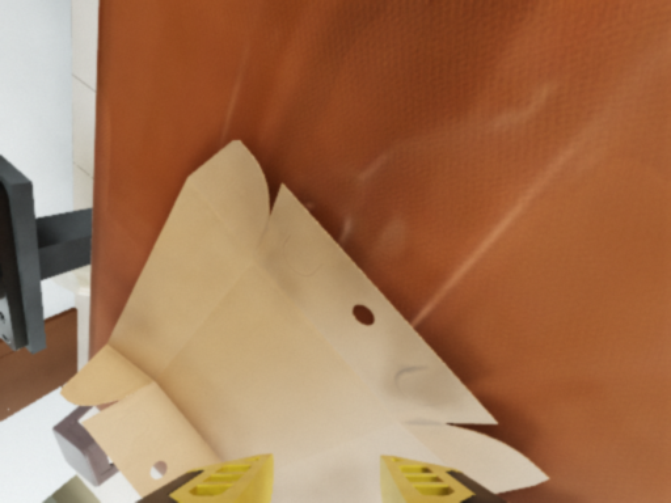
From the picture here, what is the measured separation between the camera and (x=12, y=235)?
239 mm

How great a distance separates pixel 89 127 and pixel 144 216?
60.62 inches

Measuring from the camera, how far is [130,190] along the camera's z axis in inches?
7.26

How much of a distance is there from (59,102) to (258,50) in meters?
1.685

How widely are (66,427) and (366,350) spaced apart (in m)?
1.973

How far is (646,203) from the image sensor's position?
0.085 meters

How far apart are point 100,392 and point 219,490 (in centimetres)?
19.8

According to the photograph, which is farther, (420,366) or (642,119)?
(420,366)

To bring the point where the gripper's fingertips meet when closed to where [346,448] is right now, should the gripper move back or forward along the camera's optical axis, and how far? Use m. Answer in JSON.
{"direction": "forward", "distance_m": 0.040}

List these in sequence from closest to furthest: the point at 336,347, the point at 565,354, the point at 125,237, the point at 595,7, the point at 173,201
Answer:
the point at 595,7 → the point at 565,354 → the point at 336,347 → the point at 173,201 → the point at 125,237

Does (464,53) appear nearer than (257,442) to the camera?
Yes

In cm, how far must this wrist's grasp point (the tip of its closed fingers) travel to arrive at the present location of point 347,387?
3.7

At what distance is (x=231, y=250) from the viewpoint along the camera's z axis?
0.158 metres

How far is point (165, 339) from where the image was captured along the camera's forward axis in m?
0.217

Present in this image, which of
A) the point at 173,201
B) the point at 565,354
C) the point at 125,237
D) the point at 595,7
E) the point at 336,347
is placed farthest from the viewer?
the point at 125,237

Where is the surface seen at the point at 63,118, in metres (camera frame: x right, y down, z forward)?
(-1.171, -0.573, 1.306)

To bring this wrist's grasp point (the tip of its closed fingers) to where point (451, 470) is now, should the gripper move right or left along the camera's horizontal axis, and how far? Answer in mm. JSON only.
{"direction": "right", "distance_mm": 45}

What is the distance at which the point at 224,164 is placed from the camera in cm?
13.0

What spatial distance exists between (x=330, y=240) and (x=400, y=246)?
0.028 m

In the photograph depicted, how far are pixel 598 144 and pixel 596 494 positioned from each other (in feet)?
0.439

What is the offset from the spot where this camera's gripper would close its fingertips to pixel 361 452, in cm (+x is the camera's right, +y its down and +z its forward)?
(1.8, 1.5, 3.5)

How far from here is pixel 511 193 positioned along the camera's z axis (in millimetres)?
98

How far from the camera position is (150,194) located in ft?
0.582

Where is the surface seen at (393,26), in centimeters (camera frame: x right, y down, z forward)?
(1.9, -7.2, 9.7)

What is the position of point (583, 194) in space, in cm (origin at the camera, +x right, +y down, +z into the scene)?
(7.4, -1.7, 9.0)

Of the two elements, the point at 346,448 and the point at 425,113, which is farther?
the point at 346,448

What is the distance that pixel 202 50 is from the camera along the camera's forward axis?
130 millimetres
